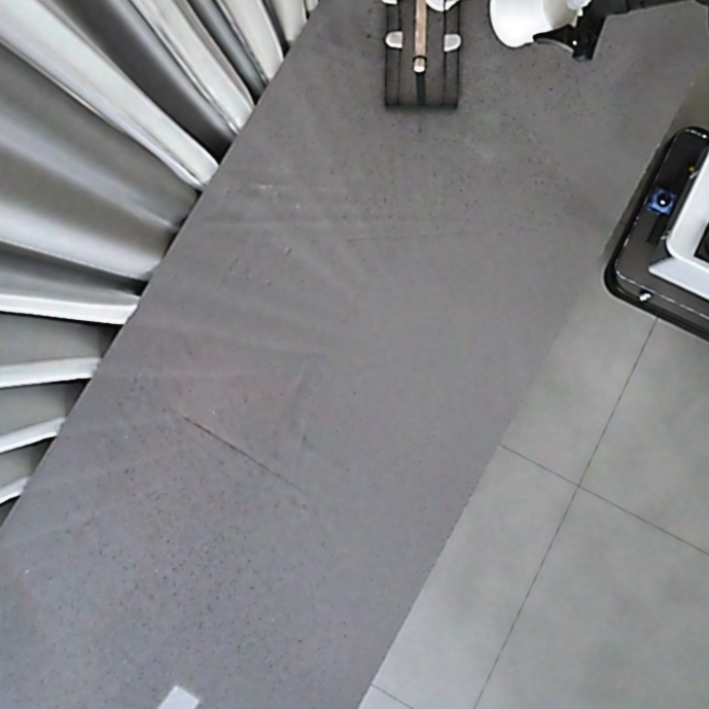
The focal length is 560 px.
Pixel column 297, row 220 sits 978 mm from the camera.
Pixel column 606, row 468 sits 1715 mm from the camera.
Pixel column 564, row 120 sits 919 mm from the camera.
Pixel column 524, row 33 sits 699 mm from the camera.
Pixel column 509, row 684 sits 1751 mm from the camera.
